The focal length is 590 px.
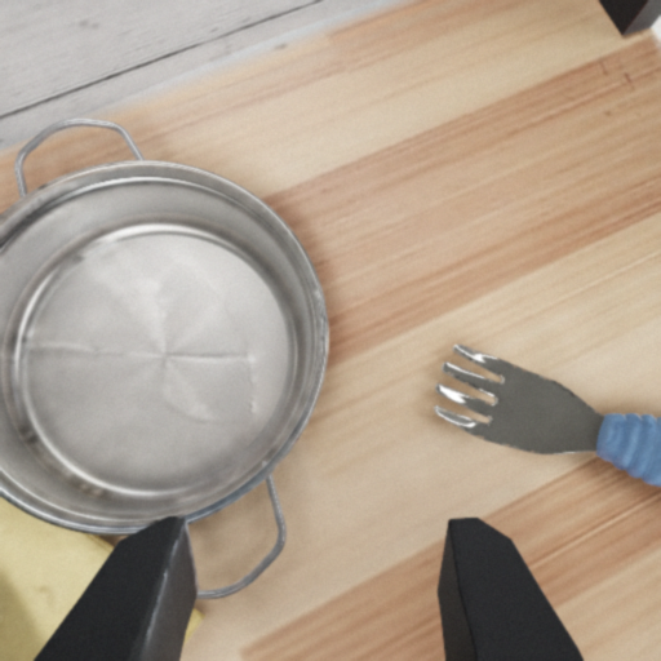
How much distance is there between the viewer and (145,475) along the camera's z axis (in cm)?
17.1

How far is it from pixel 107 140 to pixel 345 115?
0.080m

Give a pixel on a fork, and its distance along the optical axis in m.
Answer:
[531,396], 0.183 m

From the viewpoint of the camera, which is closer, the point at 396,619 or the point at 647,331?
the point at 396,619

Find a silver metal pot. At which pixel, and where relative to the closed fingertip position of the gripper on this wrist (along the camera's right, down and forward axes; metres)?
[212,328], offset (-0.033, -0.046, 0.064)

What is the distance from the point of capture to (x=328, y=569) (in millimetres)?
170

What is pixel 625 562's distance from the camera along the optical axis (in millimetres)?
176

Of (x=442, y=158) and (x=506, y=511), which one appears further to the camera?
(x=442, y=158)

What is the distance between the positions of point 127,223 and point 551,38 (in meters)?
0.166

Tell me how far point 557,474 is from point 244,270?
115mm

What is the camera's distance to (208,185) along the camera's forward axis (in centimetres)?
16.7

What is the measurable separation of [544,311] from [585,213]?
0.039 metres

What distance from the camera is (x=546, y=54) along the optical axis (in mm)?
216

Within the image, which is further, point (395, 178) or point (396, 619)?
point (395, 178)

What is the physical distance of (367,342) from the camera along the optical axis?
7.34 inches

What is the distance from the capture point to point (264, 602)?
0.167 meters

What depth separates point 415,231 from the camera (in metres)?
0.196

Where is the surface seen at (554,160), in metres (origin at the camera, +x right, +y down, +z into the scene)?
(0.078, -0.059, 0.206)

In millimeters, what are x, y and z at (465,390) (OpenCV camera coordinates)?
(42, 19, 185)
